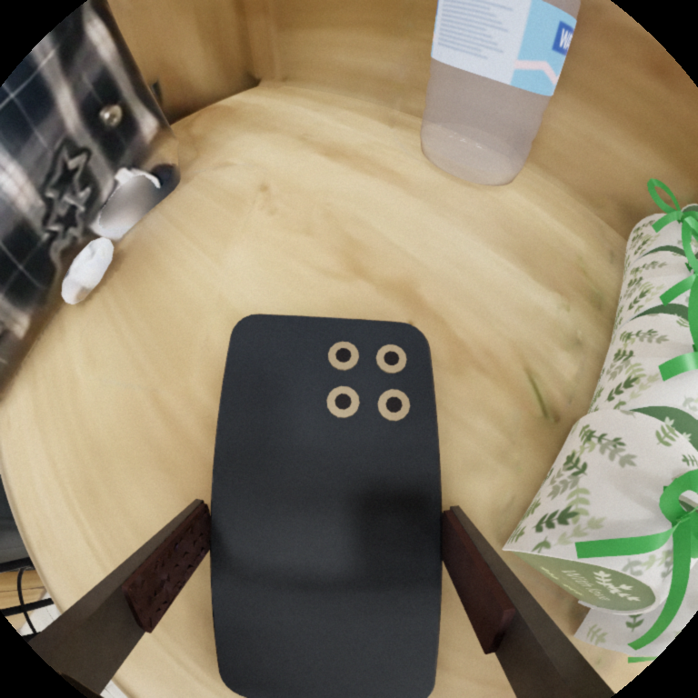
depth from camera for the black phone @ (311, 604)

It's roughly 80 millimeters from the lens.

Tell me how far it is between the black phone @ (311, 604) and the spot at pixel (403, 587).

I get 34 millimeters.

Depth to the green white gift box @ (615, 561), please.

About 46 millimeters from the camera.

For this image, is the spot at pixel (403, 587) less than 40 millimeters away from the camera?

No

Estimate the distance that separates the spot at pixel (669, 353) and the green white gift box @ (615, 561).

91 millimeters

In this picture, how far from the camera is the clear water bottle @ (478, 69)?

Depth: 108 millimeters.

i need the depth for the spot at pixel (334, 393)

113 millimeters.

